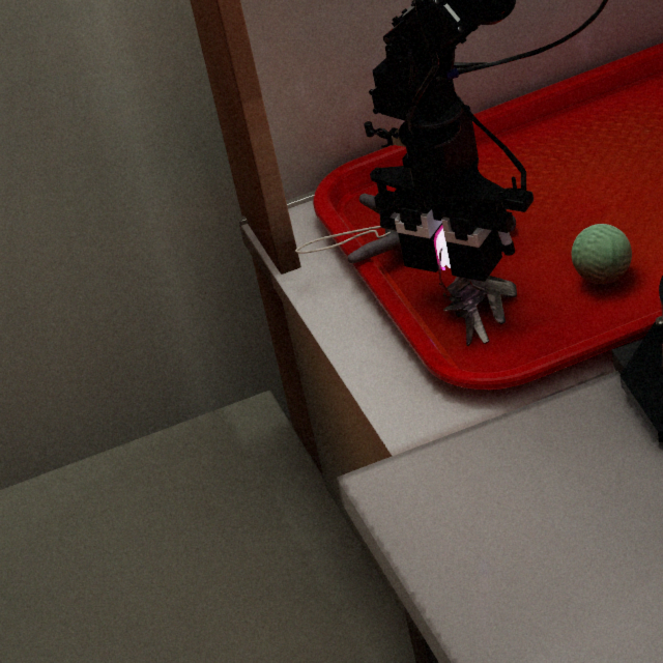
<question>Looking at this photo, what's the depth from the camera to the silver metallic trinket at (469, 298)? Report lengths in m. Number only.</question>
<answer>1.8</answer>
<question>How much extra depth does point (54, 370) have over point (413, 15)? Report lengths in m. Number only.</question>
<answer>0.5</answer>
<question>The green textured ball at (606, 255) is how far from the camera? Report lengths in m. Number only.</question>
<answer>1.8</answer>
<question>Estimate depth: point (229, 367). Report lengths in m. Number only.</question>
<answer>2.2</answer>
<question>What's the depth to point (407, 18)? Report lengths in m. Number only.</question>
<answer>1.7</answer>
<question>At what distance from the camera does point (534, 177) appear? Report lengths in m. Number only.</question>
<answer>1.9</answer>
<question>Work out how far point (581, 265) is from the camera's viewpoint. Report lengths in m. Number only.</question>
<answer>1.8</answer>
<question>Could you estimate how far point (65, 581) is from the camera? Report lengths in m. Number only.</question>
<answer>2.0</answer>
